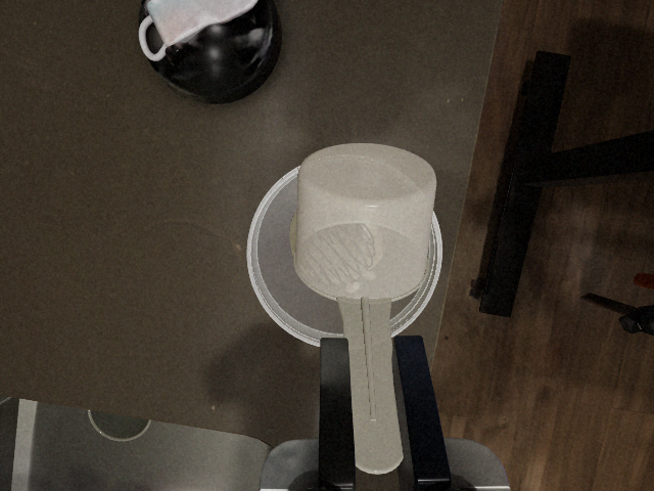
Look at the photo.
How far away from the viewer does the spot at <519, 227> sit?
(1) 1126 millimeters (2) 2314 millimeters (3) 1614 millimeters
1
Report the depth value at the white plastic scoop near <337, 222>.
(1) 22 millimeters (2) 124 millimeters (3) 39 millimeters (4) 70 millimeters
2
quick q: the spot at <455, 75> farther from cam than the spot at <508, 404>?
(1) Yes (2) No
2
In this picture, how far from the camera is the spot at <140, 159>?
(1) 176 millimeters (2) 321 millimeters (3) 96 millimeters (4) 53 millimeters
2
What is the true 3D distance from the white plastic scoop near <337, 222> to the spot at <591, 128>?
(1) 2667 millimeters (2) 695 millimeters (3) 1361 millimeters
3
